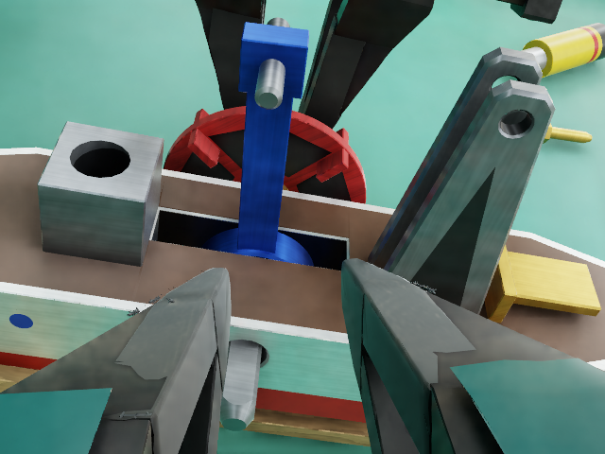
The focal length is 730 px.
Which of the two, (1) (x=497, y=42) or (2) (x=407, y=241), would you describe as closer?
(2) (x=407, y=241)

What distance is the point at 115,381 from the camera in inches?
3.63

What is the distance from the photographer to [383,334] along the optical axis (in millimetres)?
111

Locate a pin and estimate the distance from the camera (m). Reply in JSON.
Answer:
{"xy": [564, 136], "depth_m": 0.369}

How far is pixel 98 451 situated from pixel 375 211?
0.161 meters

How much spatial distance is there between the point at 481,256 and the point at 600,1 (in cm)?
39.7

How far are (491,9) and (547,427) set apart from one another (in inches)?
17.40

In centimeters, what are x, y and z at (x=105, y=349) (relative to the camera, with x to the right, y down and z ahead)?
(-2.8, 1.8, 10.5)

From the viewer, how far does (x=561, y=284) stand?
0.689 ft

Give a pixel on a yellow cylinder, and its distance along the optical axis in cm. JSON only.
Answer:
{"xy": [547, 48], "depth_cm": 40.4}

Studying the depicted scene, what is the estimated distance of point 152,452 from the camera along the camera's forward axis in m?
0.082

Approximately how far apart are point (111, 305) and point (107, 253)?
0.015 metres

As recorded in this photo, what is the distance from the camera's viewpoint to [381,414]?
0.126 metres

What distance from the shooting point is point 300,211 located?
22.3 centimetres

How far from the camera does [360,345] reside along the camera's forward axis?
136 millimetres

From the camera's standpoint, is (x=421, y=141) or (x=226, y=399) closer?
(x=226, y=399)

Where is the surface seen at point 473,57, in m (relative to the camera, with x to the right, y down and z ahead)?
(0.100, -0.099, 0.423)

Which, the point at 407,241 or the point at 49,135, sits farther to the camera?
the point at 49,135

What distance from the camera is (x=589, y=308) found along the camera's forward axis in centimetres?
20.6
